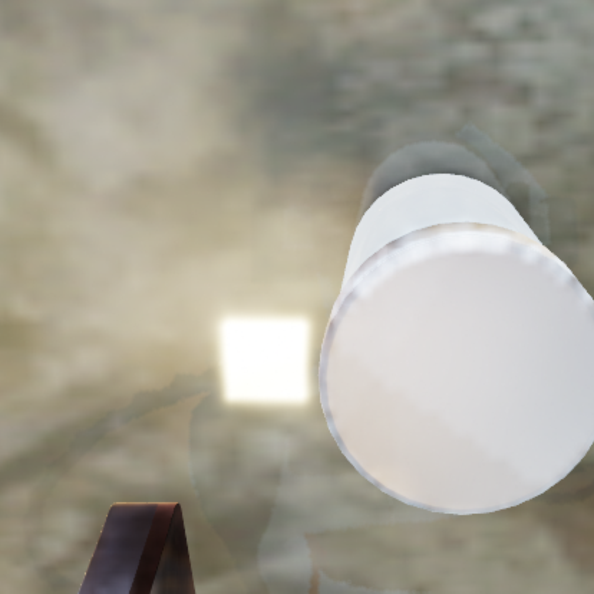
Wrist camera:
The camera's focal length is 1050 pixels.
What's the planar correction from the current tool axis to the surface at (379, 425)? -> left by 0.012m; down by 0.011m
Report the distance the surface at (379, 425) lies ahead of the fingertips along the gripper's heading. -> 0.030m
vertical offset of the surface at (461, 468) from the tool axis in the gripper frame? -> down by 0.017m
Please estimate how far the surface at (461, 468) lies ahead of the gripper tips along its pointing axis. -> 0.028m
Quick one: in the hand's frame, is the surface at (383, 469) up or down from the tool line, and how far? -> down by 0.017m
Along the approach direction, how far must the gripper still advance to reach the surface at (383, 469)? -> 0.028m
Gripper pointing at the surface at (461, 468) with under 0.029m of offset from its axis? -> yes
